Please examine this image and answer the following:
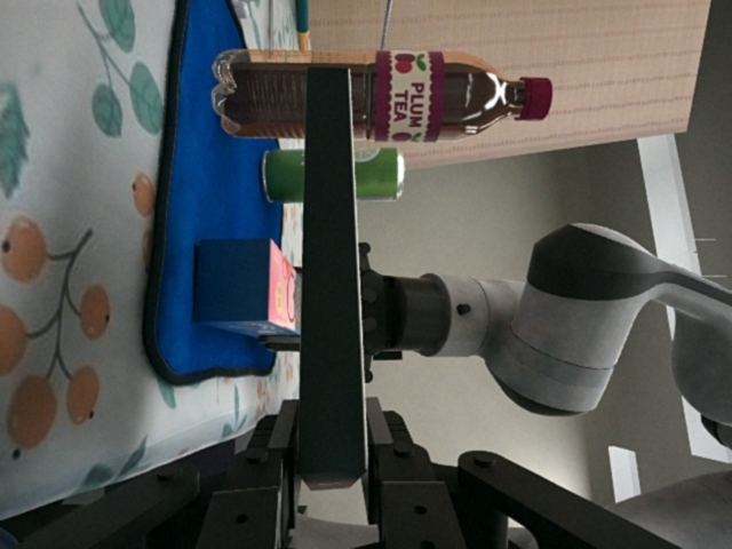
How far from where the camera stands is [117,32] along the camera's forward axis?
0.201 m

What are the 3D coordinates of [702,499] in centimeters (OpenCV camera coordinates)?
(40.4, 27.0, 53.0)

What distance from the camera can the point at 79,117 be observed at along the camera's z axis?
6.81 inches

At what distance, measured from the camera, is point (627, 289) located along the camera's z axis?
356 millimetres

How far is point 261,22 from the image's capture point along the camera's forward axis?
489mm

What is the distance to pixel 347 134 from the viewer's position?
15.7 cm

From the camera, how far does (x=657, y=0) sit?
1093 mm

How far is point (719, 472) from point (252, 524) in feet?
2.372

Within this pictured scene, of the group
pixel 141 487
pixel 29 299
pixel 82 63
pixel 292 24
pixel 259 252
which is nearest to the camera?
pixel 141 487

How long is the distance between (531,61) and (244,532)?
128.0 centimetres

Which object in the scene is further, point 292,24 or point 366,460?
point 292,24

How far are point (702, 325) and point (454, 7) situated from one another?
0.962 meters

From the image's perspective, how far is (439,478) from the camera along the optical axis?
0.345ft

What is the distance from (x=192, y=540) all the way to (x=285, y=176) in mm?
392

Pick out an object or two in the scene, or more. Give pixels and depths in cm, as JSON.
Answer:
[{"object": "flat box", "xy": [341, 355], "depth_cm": 11.8}, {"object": "drink bottle", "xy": [463, 89], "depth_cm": 30.0}]

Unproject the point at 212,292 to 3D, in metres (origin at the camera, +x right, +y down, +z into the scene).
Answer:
(-0.094, 0.011, 0.269)

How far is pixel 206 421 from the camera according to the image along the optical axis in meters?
0.300

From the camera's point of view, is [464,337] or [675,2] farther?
[675,2]
